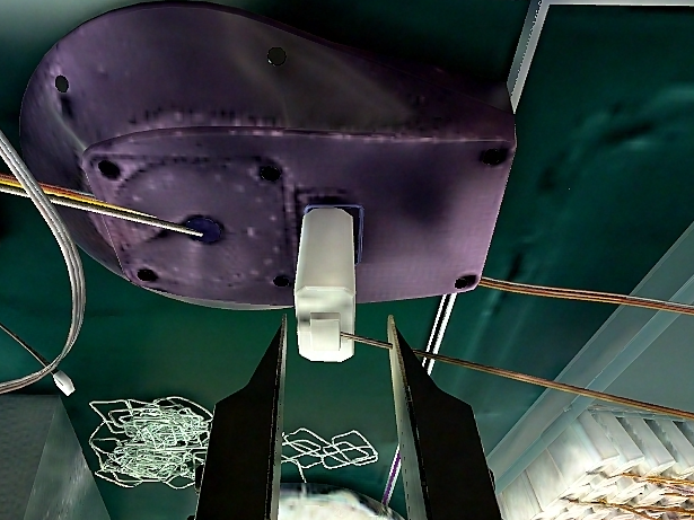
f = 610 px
1. Checking: how far is the white connector near (319, 324) from my camera right now?
14.3 cm.
2. Checking: how far is point (286, 384) from my camera right now?
27.6 cm.
3. Checking: how far is point (664, 250) from my camera right now?
22.5 cm.
4. Checking: how far is point (217, 88) from my camera right now?
14.1 cm.
5. Checking: how far is point (517, 82) from my camera right now?
16.9 cm.
6. Checking: how far is point (412, 272) from my camera right now?
18.3 cm.
7. Estimate the camera's range to point (533, 465).
32.4 cm.
8. distance from camera to point (128, 201)?
16.1 cm.
